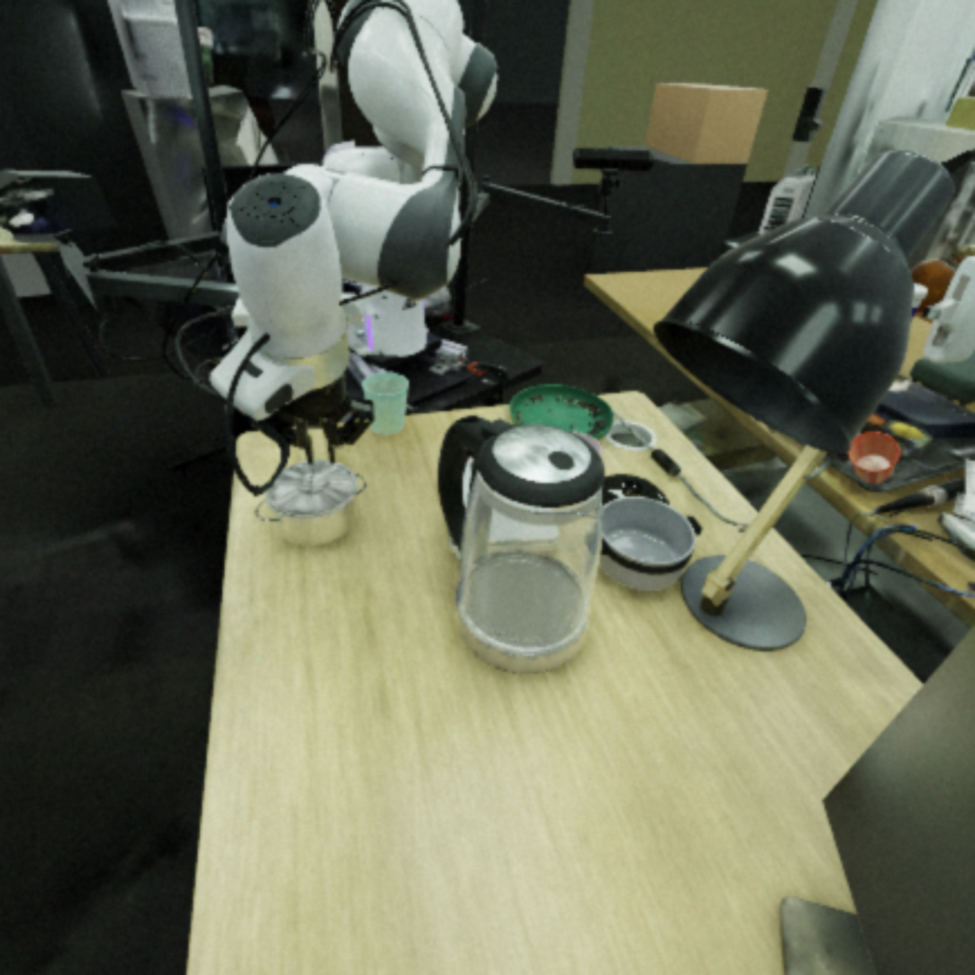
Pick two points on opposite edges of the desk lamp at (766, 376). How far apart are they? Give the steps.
Physical size: about 15.0 cm
Opposite edges: (656, 335), (870, 415)
Size in the image = sqrt((870 - 656)^2 + (415 - 335)^2) = 228 px
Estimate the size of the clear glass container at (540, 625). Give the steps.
Physical size: about 27.1 cm
Opposite edges: (521, 425), (521, 673)
Size in the image = 673 - 425 = 248 px
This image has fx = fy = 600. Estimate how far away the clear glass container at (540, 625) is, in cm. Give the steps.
Distance from the camera = focal length * physical size / size in the image = 600 * 27.1 / 248 = 65.6 cm
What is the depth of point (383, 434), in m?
1.025
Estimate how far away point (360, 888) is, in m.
0.491
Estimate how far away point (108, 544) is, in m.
1.869
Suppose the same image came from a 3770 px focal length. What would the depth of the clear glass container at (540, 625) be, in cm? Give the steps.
Distance from the camera = focal length * physical size / size in the image = 3770 * 27.1 / 248 = 412.0 cm
